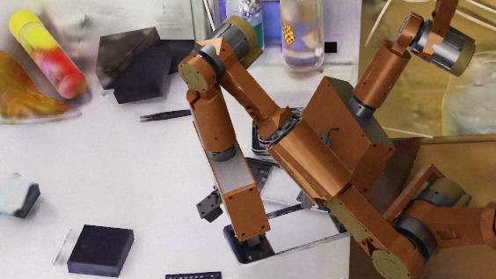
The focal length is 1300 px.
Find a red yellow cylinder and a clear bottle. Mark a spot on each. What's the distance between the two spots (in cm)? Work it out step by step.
Red yellow cylinder: pixel (52, 66), depth ≈ 214.8 cm
Clear bottle: pixel (310, 56), depth ≈ 215.5 cm
Offset in the image plane ≈ 42.6 cm
Depth offset = 215.5 - 214.8 = 0.7 cm
Straight-line distance = √(offset in the image plane² + depth offset²) = √(42.6² + 0.7²) = 42.6 cm
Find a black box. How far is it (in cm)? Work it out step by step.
Pixel: (89, 251)
Edges: (73, 248), (128, 254)
Size in pixels = √((128 - 73)² + (254 - 248)²) = 55 px
True size ≈ 7.8 cm
Distance = focal length × true size / size in pixels = 1300 × 7.8 / 55 = 184.4 cm
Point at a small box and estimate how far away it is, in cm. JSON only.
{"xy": [23, 196], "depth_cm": 193.7}
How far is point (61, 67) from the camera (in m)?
2.138
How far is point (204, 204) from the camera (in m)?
1.687
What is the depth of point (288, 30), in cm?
212.8
